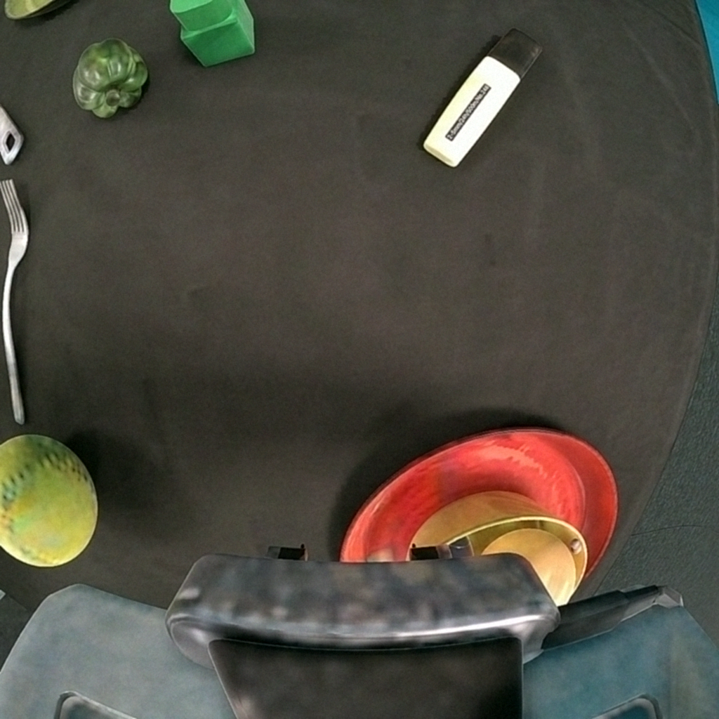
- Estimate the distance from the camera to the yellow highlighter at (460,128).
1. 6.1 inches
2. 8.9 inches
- 1.
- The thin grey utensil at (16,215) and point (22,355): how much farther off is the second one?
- 1.2 inches
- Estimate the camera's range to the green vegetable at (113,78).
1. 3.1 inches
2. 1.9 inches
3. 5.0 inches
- 3.
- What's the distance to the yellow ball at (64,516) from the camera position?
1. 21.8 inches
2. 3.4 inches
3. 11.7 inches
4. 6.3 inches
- 4.
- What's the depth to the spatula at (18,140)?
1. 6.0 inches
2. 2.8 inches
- 1.
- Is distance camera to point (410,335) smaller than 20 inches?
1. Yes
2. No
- 1.
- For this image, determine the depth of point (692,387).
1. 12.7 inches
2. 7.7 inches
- 2.
